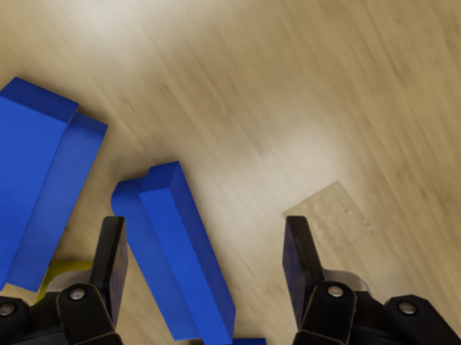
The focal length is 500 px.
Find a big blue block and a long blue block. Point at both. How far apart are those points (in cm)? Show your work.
Big blue block: pixel (28, 187), depth ≈ 27.9 cm
Long blue block: pixel (158, 195), depth ≈ 28.1 cm
Gap across the image ≈ 7.3 cm
Depth gap = 28.1 − 27.9 = 0.2 cm
Distance = √(gap across the image² + depth gap²) = √(7.3² + 0.2²) = 7.3 cm
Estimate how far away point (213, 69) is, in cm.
28.3
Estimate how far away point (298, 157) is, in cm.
30.8
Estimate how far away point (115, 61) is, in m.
0.28
